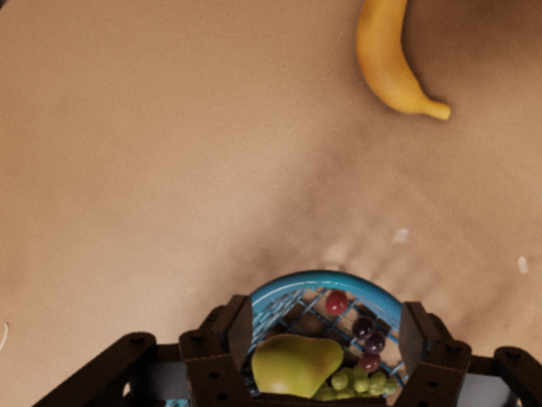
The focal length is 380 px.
How close are the fingertips to the banana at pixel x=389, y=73, distance-wise? I need it in millimeters. I estimate 224 millimeters.
How close are the fingertips to the green fruit at pixel x=276, y=356, distance-wise? I need it in millimeters. I estimate 186 millimeters.
How close are the fingertips to the point at x=162, y=160, distance-wise? I need it in millimeters. I estimate 271 millimeters.
How close are the fingertips to the basket at pixel x=287, y=290, distance-wise? I need it in millimeters. I estimate 38 millimeters.
How close are the fingertips to the point at x=478, y=243, distance-wise? I need it in millimeters. I estimate 254 millimeters.
